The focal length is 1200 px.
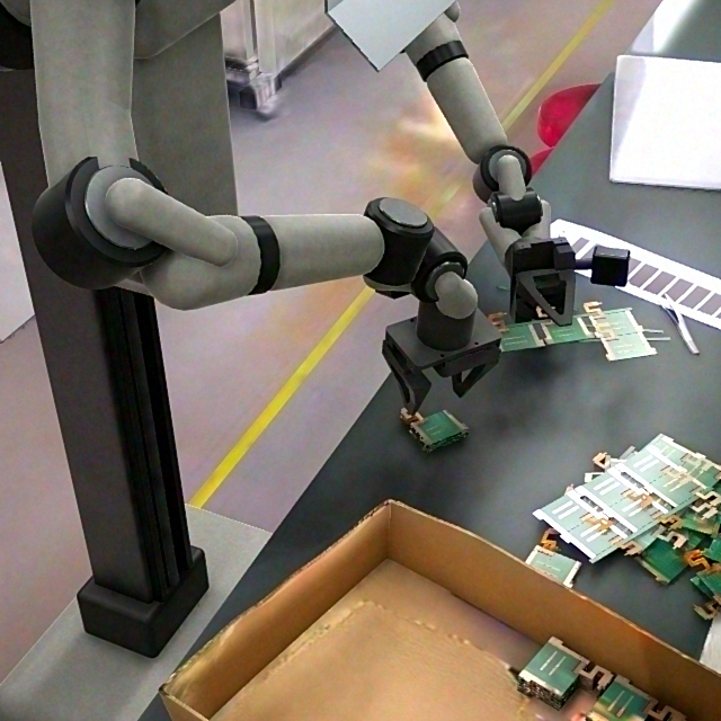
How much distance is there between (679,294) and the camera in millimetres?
1474

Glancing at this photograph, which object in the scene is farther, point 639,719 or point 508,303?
point 508,303

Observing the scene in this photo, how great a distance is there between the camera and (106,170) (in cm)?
85.8

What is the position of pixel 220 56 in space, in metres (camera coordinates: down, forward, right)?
(-0.317, 1.250, -0.146)

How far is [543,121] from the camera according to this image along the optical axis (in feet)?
8.382

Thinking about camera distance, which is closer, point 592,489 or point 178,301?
point 178,301

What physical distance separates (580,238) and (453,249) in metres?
0.528

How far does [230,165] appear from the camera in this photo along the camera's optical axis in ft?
4.353

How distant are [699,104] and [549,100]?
817 millimetres

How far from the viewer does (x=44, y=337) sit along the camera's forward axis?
4.790 feet

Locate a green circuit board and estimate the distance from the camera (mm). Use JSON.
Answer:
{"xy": [582, 532], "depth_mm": 1137}

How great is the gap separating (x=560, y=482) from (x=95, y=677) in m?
0.827

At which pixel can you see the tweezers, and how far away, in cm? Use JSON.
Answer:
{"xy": [682, 325], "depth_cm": 141.9}

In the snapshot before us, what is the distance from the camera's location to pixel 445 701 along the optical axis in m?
0.996

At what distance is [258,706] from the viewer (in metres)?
0.996

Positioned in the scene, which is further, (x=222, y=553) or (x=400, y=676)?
(x=222, y=553)

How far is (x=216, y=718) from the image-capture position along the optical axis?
98.9 cm

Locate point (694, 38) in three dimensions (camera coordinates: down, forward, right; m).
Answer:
(-0.566, 2.108, 0.588)

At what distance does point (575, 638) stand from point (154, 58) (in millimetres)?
658
